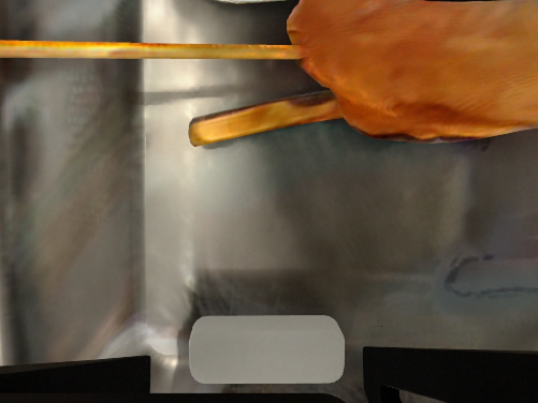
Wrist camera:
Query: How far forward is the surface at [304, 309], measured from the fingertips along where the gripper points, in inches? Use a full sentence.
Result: In the pointing direction, the distance still to close between the jaws and the surface at [304, 309] is 0.7 in.
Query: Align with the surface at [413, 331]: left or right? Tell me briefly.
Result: Measured against the claw, the surface at [413, 331] lies right.
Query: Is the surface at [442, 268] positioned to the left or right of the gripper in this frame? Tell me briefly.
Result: Measured against the claw, the surface at [442, 268] lies right.
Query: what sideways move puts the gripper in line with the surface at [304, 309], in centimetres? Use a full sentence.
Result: Compared with the fingertips, the surface at [304, 309] sits off to the side by 2.0 cm to the right.
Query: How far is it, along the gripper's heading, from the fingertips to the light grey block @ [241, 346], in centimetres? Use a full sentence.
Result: Looking down the gripper's axis, the fingertips are behind the light grey block @ [241, 346] by 0.8 cm.
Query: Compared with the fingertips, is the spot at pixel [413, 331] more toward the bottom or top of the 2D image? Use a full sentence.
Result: The spot at pixel [413, 331] is nearer the top of the 2D image than the fingertips.
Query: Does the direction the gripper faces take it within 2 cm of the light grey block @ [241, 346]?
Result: Yes
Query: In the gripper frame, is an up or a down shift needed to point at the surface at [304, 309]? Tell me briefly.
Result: Go up.
